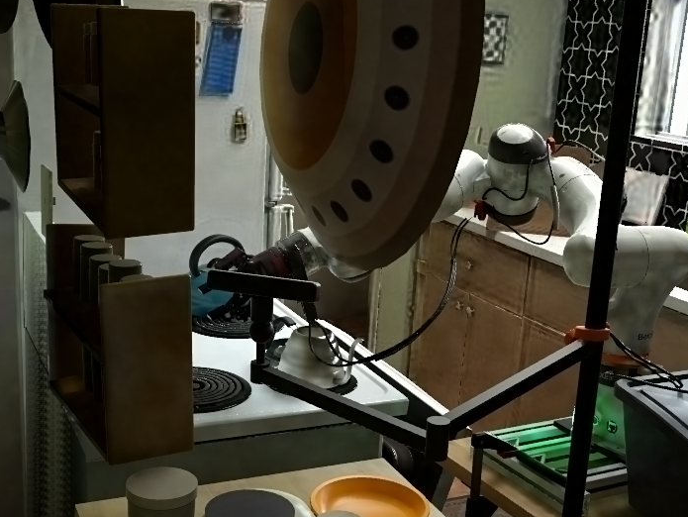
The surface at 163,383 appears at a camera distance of 1198 mm.
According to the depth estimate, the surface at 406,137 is 526 mm from the camera.
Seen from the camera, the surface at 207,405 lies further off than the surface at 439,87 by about 1455 mm.
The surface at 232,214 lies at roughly 2754 mm from the camera.
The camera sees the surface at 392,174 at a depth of 540 mm.
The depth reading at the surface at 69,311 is 1317 mm.
